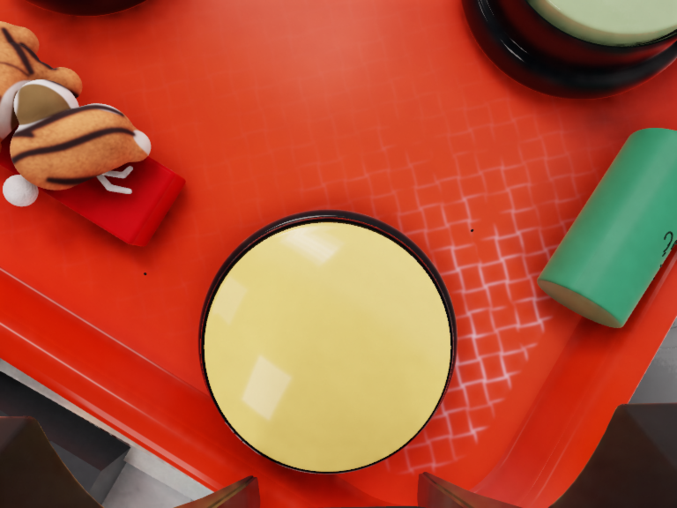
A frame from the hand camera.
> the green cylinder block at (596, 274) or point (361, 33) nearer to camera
the green cylinder block at (596, 274)
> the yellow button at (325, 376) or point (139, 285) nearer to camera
the yellow button at (325, 376)
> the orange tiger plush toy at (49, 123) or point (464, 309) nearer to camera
the orange tiger plush toy at (49, 123)
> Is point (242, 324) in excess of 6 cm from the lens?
yes
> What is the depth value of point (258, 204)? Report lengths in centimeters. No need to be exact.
roughly 18 cm
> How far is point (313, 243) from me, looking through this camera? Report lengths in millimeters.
roughly 138 mm
